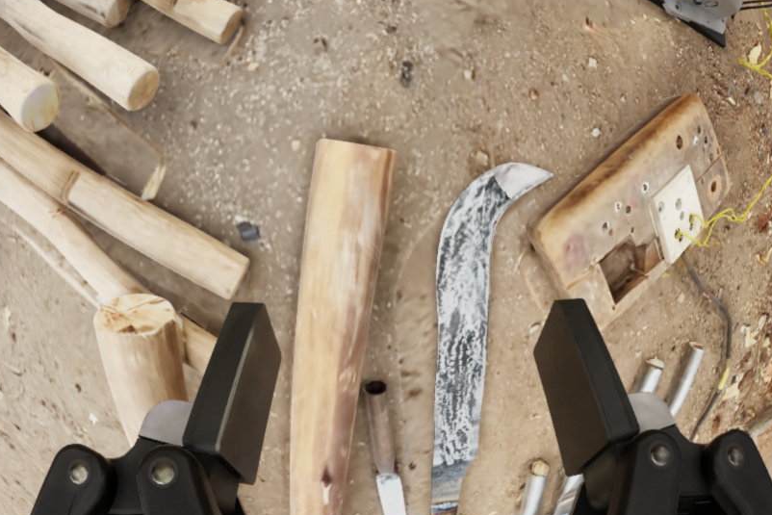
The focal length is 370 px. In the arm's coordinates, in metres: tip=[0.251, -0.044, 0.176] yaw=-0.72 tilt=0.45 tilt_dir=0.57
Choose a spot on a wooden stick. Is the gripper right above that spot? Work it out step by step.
Wooden stick: pixel (222, 12)
Where the gripper would land: (362, 211)
Offset right in the image ≈ -0.118 m
Offset up in the image ≈ 0.168 m
Image right, in the arm's axes = (cos(yaw), sin(yaw)) = (cos(-0.72), sin(-0.72)) = (0.752, -0.659)
Image up, in the arm's axes = (-sin(yaw), cos(yaw)) = (0.659, 0.752)
Move = offset right · image right + offset up · image up = -0.118 · (0.752, -0.659) + 0.168 · (0.659, 0.752) = (0.022, 0.204) m
Target = tip + move = (0.251, -0.044) + (0.022, 0.204) = (0.273, 0.160) m
Length of the move = √(0.022² + 0.204²) = 0.205 m
Lined up (within 0.02 m)? 0.205 ≥ 0.02, so no
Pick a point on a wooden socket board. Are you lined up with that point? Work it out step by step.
Wooden socket board: pixel (605, 251)
Where the gripper would land: (362, 211)
Offset right in the image ≈ 0.250 m
Offset up in the image ≈ -0.049 m
Image right, in the arm's axes = (cos(yaw), sin(yaw)) = (cos(-0.72), sin(-0.72)) = (0.752, -0.659)
Image up, in the arm's axes = (-sin(yaw), cos(yaw)) = (0.659, 0.752)
Move = offset right · image right + offset up · image up = 0.250 · (0.752, -0.659) + (-0.049) · (0.659, 0.752) = (0.156, -0.202) m
Target = tip + move = (0.251, -0.044) + (0.156, -0.202) = (0.407, -0.246) m
Length of the move = √(0.156² + (-0.202)²) = 0.255 m
Lined up (within 0.02 m)? 0.255 ≥ 0.02, so no
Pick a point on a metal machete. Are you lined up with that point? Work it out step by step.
Metal machete: pixel (457, 338)
Where the gripper would land: (362, 211)
Offset right in the image ≈ 0.102 m
Offset up in the image ≈ -0.146 m
Image right, in the arm's axes = (cos(yaw), sin(yaw)) = (cos(-0.72), sin(-0.72)) = (0.752, -0.659)
Image up, in the arm's axes = (-sin(yaw), cos(yaw)) = (0.659, 0.752)
Move = offset right · image right + offset up · image up = 0.102 · (0.752, -0.659) + (-0.146) · (0.659, 0.752) = (-0.020, -0.177) m
Target = tip + move = (0.251, -0.044) + (-0.020, -0.177) = (0.231, -0.221) m
Length of the move = √((-0.020)² + (-0.177)²) = 0.178 m
Lined up (within 0.02 m)? 0.178 ≥ 0.02, so no
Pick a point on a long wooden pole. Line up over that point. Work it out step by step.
Long wooden pole: pixel (318, 466)
Where the gripper would land: (362, 211)
Offset right in the image ≈ -0.051 m
Offset up in the image ≈ -0.254 m
Image right, in the arm's axes = (cos(yaw), sin(yaw)) = (cos(-0.72), sin(-0.72)) = (0.752, -0.659)
Image up, in the arm's axes = (-sin(yaw), cos(yaw)) = (0.659, 0.752)
Move = offset right · image right + offset up · image up = -0.051 · (0.752, -0.659) + (-0.254) · (0.659, 0.752) = (-0.206, -0.157) m
Target = tip + move = (0.251, -0.044) + (-0.206, -0.157) = (0.045, -0.201) m
Length of the move = √((-0.206)² + (-0.157)²) = 0.259 m
Lined up before moving (within 0.02 m)? 0.259 ≥ 0.02, so no
